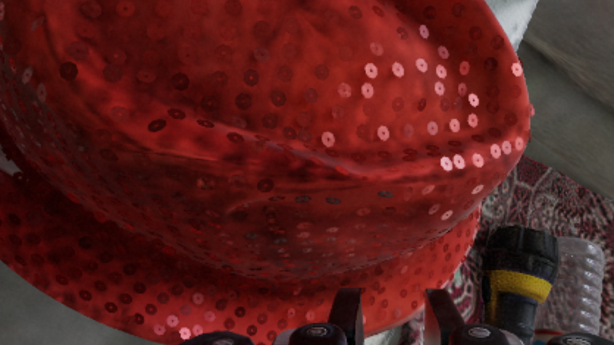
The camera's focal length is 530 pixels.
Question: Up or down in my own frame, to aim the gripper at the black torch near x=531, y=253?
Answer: down

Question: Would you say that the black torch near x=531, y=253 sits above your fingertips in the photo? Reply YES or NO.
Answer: YES.

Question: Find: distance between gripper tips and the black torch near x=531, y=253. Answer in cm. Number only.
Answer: 34.4

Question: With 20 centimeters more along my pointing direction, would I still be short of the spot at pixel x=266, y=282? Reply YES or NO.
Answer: NO.

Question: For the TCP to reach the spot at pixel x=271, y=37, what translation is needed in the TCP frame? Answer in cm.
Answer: 3.5 to the left, 8.2 up, 0.7 forward

